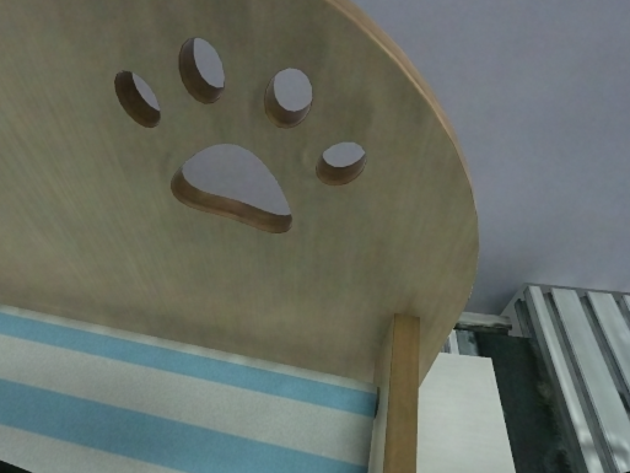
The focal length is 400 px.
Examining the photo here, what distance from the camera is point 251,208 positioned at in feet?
0.56

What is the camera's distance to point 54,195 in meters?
0.17

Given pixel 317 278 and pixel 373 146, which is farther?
pixel 317 278

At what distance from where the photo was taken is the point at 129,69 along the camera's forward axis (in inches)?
4.93

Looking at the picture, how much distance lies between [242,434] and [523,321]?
11.36 inches

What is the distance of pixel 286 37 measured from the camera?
0.11m

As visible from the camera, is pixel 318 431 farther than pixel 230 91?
Yes

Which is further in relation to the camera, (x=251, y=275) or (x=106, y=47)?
(x=251, y=275)

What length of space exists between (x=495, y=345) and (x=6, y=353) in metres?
0.34

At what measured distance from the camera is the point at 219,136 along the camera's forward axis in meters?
0.14

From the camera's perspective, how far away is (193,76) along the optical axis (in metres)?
0.13

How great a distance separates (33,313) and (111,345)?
5.1cm

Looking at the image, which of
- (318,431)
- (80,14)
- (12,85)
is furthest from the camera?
(318,431)

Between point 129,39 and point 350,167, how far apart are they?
80mm

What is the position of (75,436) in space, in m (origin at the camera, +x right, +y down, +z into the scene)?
(-0.106, 0.089, 0.161)

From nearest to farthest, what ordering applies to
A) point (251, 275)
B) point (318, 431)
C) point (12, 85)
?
point (12, 85), point (318, 431), point (251, 275)

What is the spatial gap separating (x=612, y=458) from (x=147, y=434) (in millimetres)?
289

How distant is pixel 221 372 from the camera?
7.11 inches

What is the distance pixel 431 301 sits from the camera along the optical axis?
6.86 inches

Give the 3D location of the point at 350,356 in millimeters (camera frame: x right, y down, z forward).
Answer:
(20, 69, 220)

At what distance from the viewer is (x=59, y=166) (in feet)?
0.53

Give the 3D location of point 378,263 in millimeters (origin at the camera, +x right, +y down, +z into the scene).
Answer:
(26, 12, 164)
